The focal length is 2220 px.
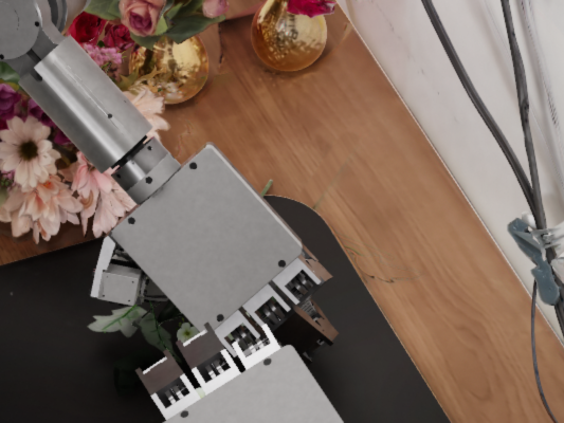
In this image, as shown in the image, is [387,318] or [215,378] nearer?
[215,378]

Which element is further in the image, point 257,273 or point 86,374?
point 86,374

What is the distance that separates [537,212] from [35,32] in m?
0.408

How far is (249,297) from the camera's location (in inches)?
62.10

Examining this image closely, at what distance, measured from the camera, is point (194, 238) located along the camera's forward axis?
5.154 ft

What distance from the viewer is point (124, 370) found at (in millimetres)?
1743

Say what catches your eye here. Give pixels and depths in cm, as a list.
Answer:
- green leafy stem (139, 316): 172.6 cm
- blue-grey clip (534, 251): 167.2 cm

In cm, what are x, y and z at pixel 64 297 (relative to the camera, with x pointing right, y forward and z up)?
(-17.6, 179.6, -7.0)

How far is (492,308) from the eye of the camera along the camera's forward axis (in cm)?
182.0

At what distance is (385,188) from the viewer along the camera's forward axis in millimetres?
1909

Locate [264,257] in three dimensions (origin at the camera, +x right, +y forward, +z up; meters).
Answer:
(-0.013, 1.573, -0.033)

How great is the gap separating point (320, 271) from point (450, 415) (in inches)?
7.90

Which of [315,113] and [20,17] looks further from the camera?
[315,113]

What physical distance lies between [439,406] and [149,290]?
0.254 meters

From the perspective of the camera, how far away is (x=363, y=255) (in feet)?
6.079

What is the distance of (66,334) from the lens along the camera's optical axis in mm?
1769

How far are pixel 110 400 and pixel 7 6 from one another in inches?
13.52

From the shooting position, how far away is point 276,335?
1595mm
